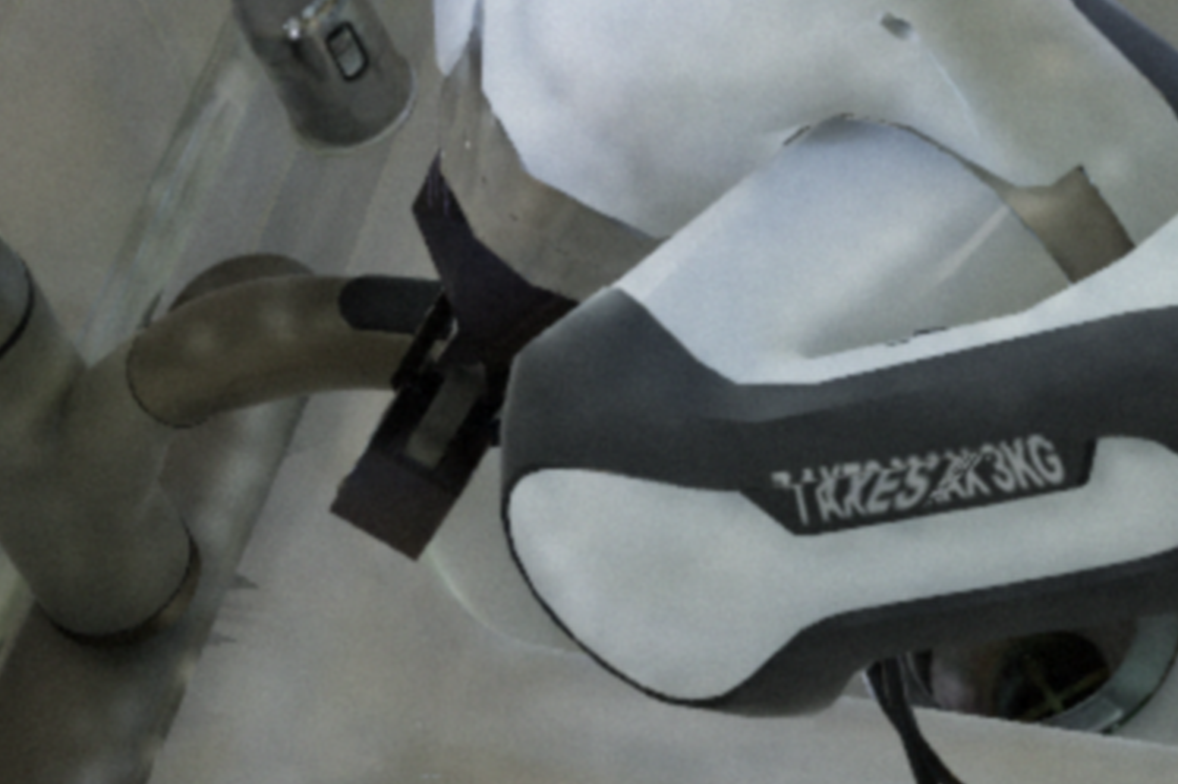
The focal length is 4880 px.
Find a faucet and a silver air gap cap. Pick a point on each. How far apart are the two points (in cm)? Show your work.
Faucet: at (105, 527), depth ≈ 148.9 cm
Silver air gap cap: at (297, 4), depth ≈ 159.5 cm
Gap in the image plane ≈ 18.0 cm
Depth gap = 159.5 - 148.9 = 10.6 cm
Total distance = sqrt(gap in the image plane^2 + depth gap^2) = sqrt(18.0^2 + 10.6^2) = 20.9 cm
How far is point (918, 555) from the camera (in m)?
0.965
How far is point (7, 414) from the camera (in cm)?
144.4
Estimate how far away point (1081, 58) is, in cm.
104.9
